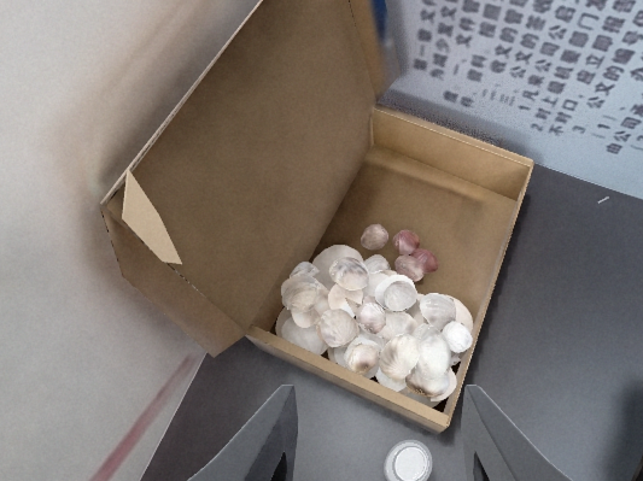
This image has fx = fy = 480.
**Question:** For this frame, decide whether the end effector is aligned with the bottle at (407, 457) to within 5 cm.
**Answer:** no

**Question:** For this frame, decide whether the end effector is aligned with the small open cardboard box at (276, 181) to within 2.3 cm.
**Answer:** no

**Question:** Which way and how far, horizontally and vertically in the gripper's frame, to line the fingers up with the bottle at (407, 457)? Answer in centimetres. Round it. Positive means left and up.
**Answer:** -1, -11

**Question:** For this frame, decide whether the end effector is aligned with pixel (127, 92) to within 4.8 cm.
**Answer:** no

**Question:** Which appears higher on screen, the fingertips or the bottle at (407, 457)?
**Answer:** the fingertips

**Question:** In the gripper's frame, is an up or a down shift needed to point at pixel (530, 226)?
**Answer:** down

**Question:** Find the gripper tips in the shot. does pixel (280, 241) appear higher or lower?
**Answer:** higher

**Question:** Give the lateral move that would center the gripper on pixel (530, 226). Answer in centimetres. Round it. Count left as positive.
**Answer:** -11

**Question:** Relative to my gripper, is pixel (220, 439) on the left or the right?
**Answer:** left

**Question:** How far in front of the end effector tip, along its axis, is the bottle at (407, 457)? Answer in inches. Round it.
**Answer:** 3

